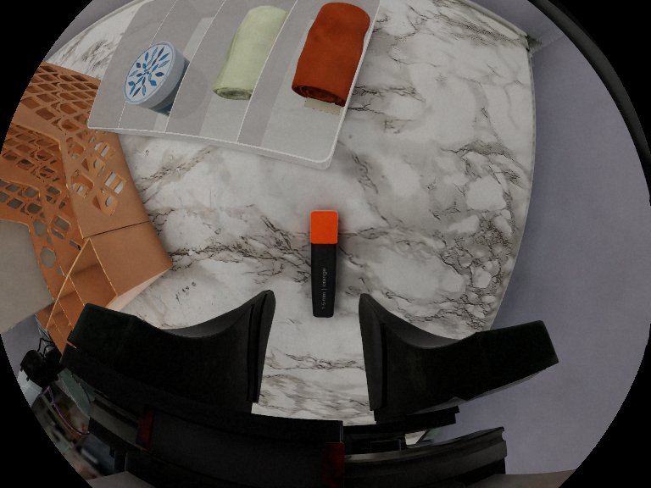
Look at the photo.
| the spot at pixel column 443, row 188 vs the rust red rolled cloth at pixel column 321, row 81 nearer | rust red rolled cloth at pixel column 321, row 81 |
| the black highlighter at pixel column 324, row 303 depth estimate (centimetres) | 22 |
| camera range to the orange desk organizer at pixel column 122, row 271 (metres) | 0.15 |
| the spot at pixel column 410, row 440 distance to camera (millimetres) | 294 |
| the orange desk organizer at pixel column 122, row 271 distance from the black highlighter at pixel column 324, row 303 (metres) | 0.20 |
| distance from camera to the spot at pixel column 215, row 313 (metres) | 0.24 |
